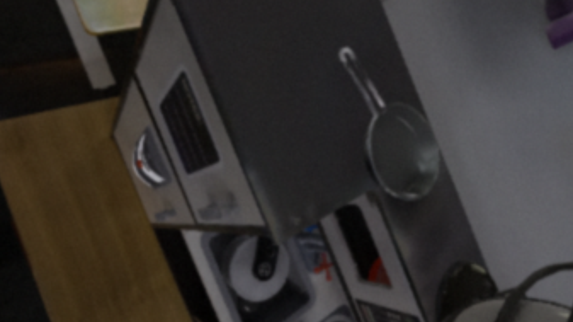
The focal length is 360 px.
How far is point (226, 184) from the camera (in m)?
0.44
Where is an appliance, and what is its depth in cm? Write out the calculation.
Pixel: (165, 41)
Endpoints: (151, 30), (231, 224)
Size in pixels = sqrt((231 - 151)^2 + (224 - 30)^2) = 210 px
True size ≈ 27.3 cm
Distance = focal length * true size / size in pixels = 360 * 27.3 / 210 = 46.8 cm
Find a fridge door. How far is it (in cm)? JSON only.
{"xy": [140, 164], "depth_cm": 68.7}
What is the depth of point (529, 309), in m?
0.17
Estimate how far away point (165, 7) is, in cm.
40.4
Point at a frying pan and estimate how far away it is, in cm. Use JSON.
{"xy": [410, 152], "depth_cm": 49.6}
